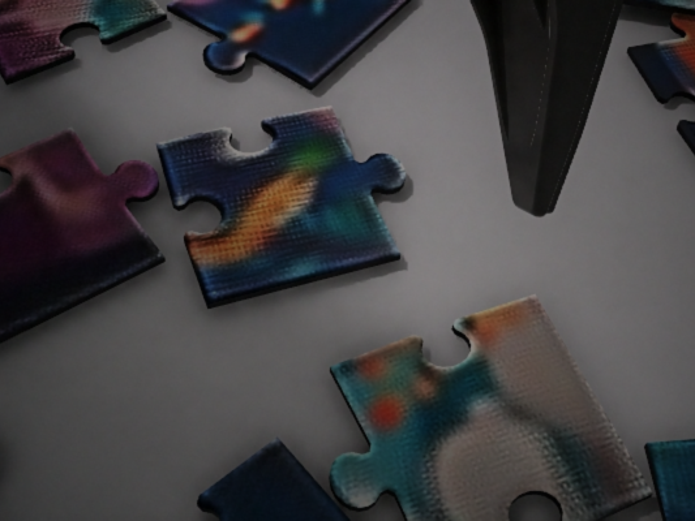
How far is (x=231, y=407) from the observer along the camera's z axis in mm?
192

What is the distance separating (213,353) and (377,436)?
0.125ft

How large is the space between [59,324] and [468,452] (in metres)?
0.087

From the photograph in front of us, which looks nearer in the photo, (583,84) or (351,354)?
(583,84)

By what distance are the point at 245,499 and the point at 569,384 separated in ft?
0.223

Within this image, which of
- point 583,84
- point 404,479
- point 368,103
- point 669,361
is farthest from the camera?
point 368,103

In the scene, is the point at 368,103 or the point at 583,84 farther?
the point at 368,103

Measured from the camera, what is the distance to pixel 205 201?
21.9 centimetres

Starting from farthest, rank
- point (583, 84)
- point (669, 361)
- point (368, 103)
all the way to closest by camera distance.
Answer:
point (368, 103), point (669, 361), point (583, 84)

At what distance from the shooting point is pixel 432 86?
0.244 meters

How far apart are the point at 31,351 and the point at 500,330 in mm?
95

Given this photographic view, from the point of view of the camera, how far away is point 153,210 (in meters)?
0.218

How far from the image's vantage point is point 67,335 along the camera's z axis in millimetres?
199

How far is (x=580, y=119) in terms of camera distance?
0.134 metres

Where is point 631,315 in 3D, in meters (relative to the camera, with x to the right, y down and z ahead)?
(0.061, 0.012, 0.209)

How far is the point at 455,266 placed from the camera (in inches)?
8.41

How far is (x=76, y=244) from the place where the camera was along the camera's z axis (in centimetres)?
20.9

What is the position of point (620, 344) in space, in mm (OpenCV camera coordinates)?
(57, 18, 204)

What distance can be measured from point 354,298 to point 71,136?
0.077 meters

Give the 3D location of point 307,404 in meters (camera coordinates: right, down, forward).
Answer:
(-0.008, 0.029, 0.193)

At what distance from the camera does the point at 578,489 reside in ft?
0.601
